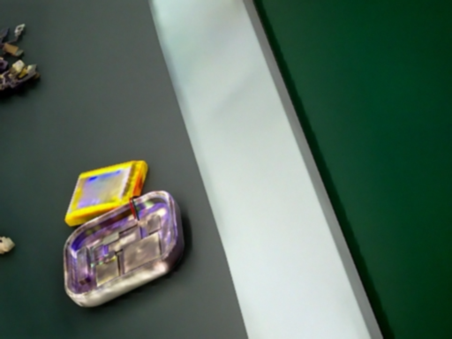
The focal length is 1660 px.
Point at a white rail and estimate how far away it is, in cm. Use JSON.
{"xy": [284, 222], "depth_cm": 61.1}
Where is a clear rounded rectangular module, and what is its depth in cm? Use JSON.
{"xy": [160, 241], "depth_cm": 63.0}
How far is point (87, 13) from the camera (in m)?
0.78
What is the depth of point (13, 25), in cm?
80.9
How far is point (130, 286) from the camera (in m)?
0.62
